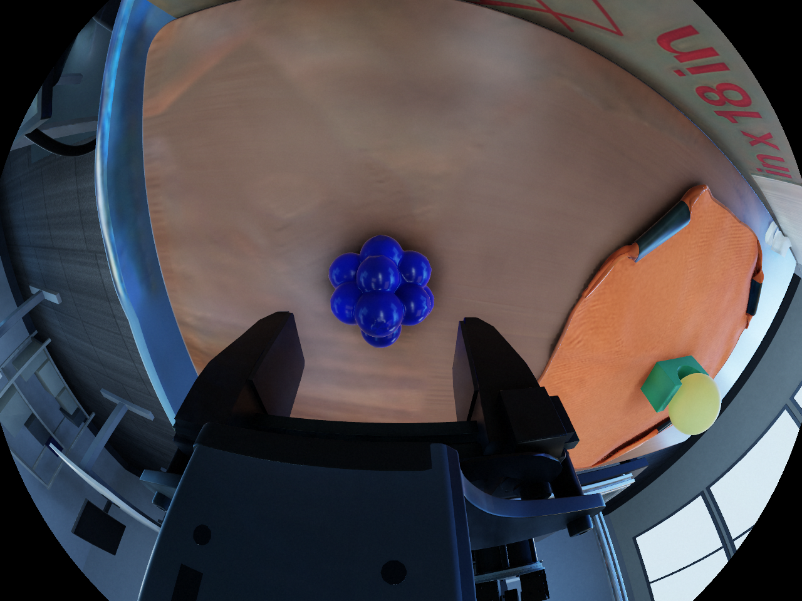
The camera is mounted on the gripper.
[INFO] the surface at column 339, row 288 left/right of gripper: left
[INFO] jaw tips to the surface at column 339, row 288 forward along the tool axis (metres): 0.02
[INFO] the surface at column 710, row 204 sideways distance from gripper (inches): 8 to the right
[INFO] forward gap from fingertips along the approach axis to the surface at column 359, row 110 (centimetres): 4
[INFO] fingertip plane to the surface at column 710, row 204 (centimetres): 4
